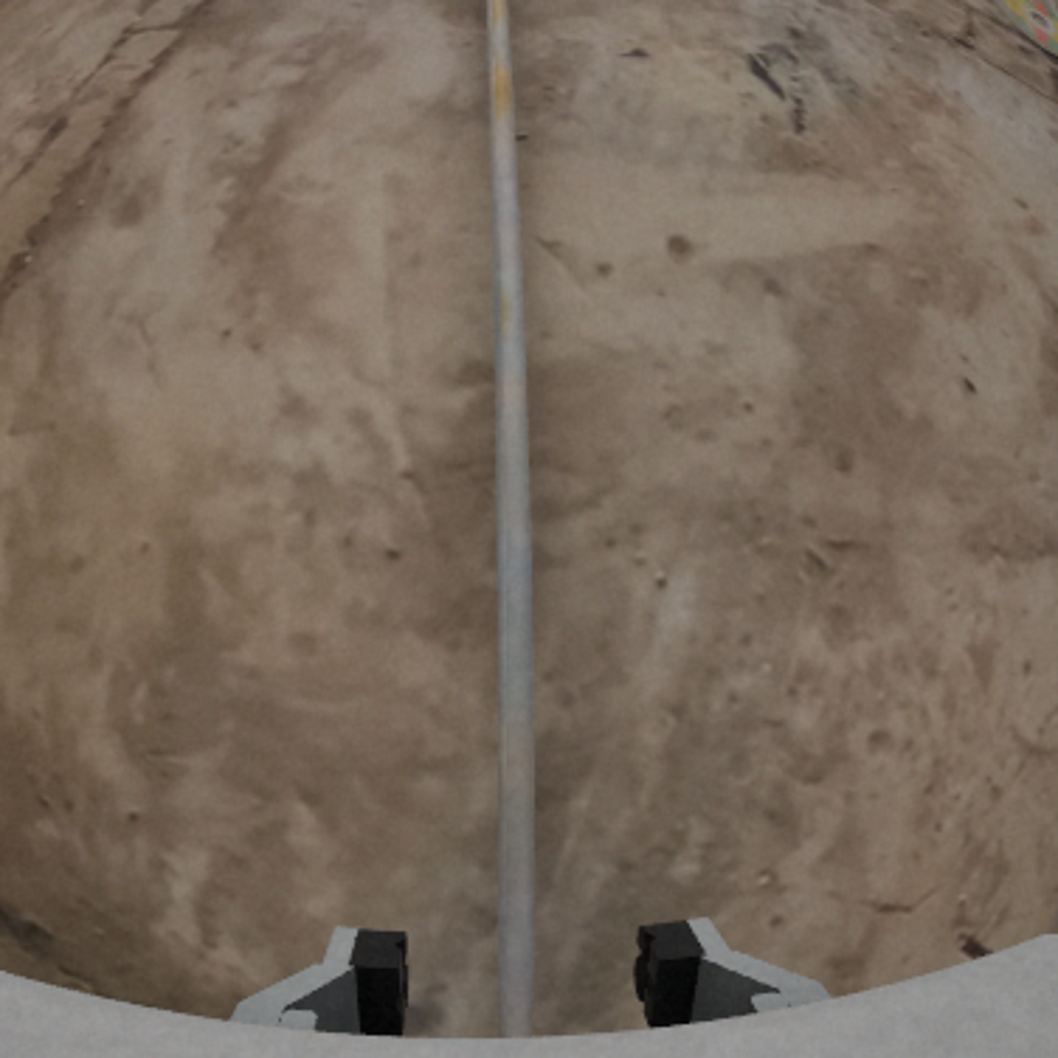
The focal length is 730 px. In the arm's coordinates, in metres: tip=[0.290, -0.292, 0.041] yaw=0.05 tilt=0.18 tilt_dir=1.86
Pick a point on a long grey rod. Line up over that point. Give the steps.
Long grey rod: at (521, 803)
Where the gripper would land: (516, 867)
Error right in the picture ~ 0.001 m
Error up in the picture ~ 0.020 m
Picture right, in the arm's axes = (cos(yaw), sin(yaw)) = (cos(0.05), sin(0.05)) = (0.999, 0.050)
Picture up, in the arm's axes = (-sin(yaw), cos(yaw)) = (-0.050, 0.999)
Move = error right * picture right + error up * picture up = 0.001 * (0.999, 0.050) + 0.020 * (-0.050, 0.999) = (0.000, 0.020) m
New position = tip + move = (0.290, -0.292) + (0.000, 0.020) = (0.290, -0.272) m
Length of the move = sqrt(0.000**2 + 0.020**2) = 0.02000 m
Lined up already (within 0.02 m)? 0.02000 >= 0.02, so no
